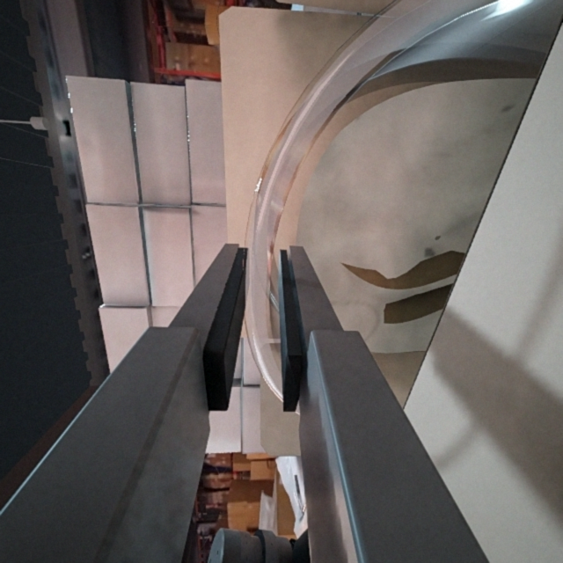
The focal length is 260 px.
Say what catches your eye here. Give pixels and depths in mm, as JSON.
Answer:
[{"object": "box", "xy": [111, 139], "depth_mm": 318}]

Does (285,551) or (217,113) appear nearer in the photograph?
(285,551)

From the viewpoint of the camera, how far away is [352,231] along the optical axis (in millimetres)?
105

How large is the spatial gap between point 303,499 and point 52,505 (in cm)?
90.0

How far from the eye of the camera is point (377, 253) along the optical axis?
0.113 metres

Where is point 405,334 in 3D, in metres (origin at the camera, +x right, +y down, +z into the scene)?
(0.059, 0.025, 0.125)

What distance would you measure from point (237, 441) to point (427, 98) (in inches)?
20.32

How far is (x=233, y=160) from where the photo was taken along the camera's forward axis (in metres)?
0.107

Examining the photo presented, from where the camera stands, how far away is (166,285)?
0.368 m

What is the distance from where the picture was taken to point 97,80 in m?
0.300

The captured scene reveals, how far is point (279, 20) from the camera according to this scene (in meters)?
0.088

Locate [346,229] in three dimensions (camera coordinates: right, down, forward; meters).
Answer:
(0.025, -0.020, 0.102)

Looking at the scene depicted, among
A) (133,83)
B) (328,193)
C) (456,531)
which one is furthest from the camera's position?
(133,83)

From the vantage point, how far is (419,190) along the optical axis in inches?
4.03

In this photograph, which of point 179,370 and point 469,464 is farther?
point 469,464

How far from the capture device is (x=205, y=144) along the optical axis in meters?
0.326

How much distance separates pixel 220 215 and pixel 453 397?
334 mm

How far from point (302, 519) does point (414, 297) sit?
0.839 meters
